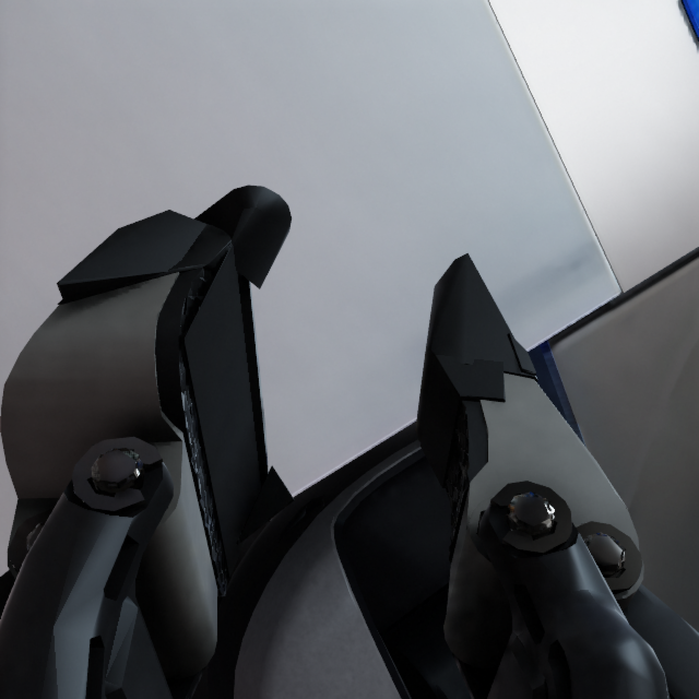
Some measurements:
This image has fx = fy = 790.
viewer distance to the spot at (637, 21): 308 mm
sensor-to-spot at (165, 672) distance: 106 mm
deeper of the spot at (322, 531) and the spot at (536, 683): the spot at (322, 531)
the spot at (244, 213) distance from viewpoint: 96 mm
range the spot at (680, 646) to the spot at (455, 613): 26 mm
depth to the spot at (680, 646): 88 mm
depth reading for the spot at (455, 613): 100 mm
